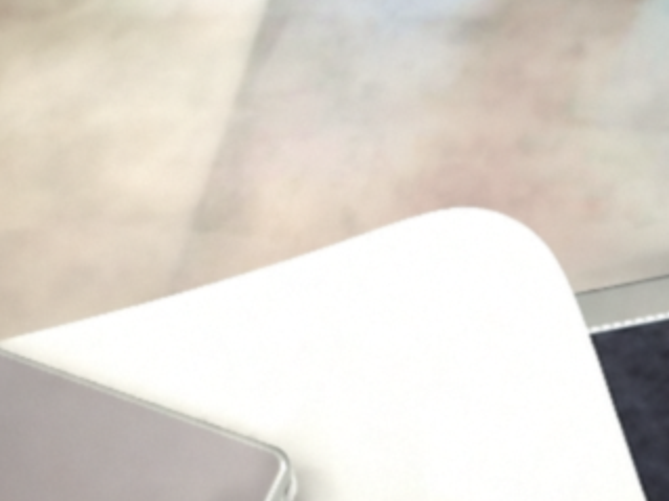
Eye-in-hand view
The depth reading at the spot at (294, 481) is 0.33 metres.
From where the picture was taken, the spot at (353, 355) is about 0.38 metres away.
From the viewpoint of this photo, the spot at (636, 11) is 1.60 metres away.
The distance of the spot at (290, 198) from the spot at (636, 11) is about 0.77 metres.
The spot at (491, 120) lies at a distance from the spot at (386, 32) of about 0.36 metres.
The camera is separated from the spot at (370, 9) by 1.78 metres.
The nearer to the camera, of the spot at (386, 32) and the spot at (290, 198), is the spot at (290, 198).
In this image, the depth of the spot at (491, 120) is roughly 1.48 metres.
